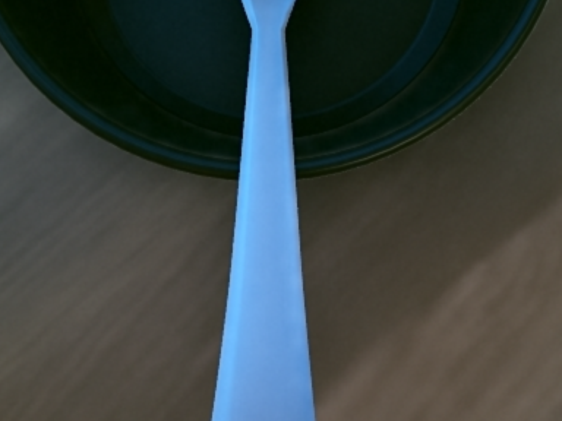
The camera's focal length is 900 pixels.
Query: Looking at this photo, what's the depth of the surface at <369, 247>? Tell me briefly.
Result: Depth: 21.9cm.
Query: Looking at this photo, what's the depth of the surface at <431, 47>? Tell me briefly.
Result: Depth: 21.6cm.
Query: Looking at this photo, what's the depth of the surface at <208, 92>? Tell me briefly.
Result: Depth: 21.9cm.
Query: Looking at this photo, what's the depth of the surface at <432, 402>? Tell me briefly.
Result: Depth: 21.4cm.
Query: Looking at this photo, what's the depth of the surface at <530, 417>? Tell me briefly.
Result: Depth: 21.2cm.
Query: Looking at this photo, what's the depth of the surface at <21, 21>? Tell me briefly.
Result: Depth: 18.9cm.
